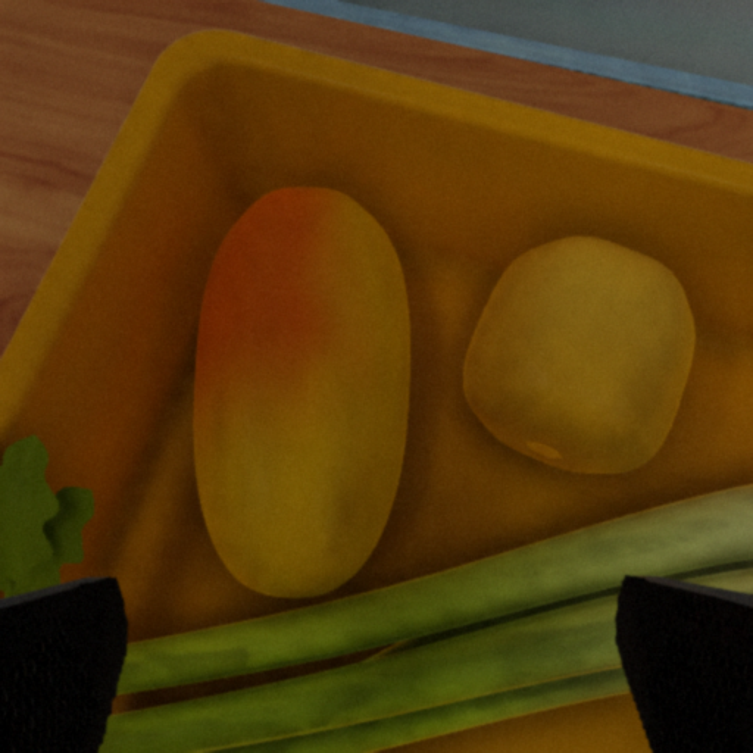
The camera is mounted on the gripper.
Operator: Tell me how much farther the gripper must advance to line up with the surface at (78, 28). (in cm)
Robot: 25.6 cm
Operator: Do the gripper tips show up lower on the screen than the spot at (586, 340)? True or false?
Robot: true
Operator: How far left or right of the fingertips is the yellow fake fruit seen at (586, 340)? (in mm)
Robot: 55 mm right
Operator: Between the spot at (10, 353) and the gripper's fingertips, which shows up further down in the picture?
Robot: the gripper's fingertips
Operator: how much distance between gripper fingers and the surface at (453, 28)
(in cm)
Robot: 28.7 cm
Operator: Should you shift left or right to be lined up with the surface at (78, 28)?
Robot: left
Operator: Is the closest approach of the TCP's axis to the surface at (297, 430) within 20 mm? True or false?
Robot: false
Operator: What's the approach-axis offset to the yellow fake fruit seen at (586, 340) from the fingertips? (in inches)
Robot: 3.9 in
